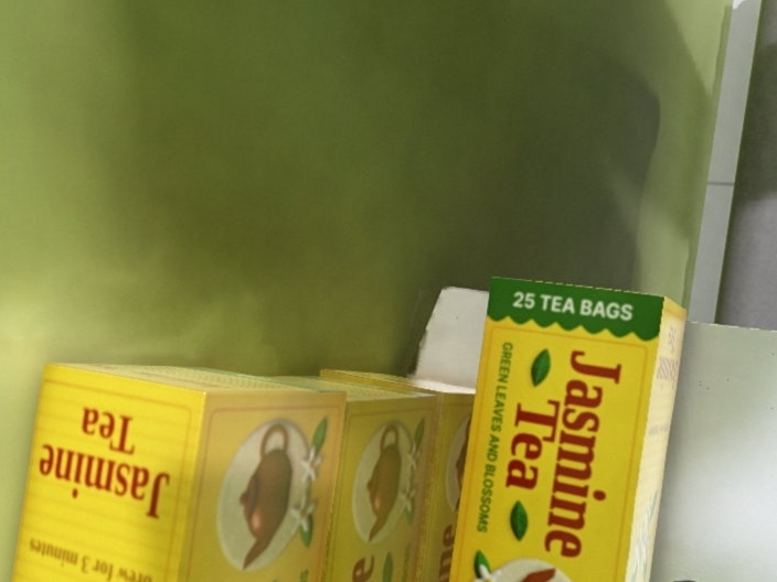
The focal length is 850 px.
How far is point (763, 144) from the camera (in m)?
0.848
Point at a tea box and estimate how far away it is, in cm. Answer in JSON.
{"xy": [564, 514], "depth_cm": 28.1}
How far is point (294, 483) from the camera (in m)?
0.223
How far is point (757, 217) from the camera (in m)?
0.844
